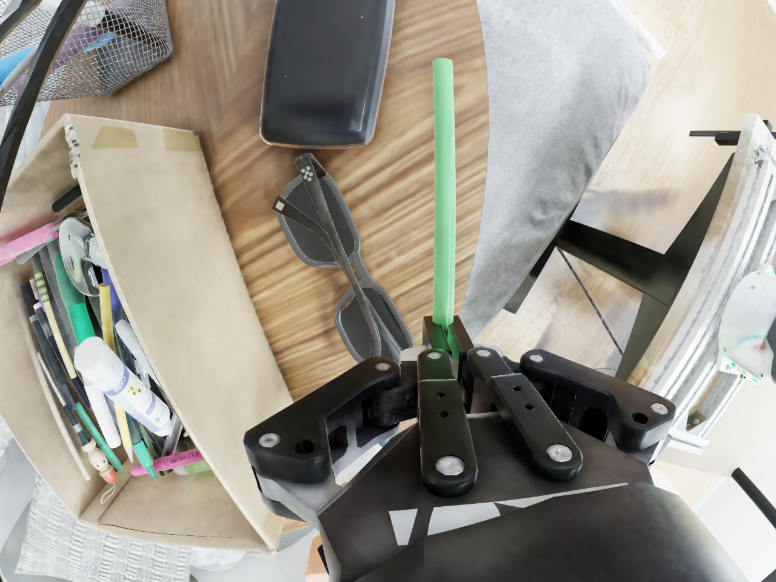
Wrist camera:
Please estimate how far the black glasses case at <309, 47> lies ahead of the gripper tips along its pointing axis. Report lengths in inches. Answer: 0.8
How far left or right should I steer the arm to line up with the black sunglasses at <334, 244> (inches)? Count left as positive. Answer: +2.0
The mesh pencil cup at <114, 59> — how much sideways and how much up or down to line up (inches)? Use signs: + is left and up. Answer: [+8.4, +6.8]
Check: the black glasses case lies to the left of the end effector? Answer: Yes
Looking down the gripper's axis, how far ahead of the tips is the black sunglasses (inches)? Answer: 1.0
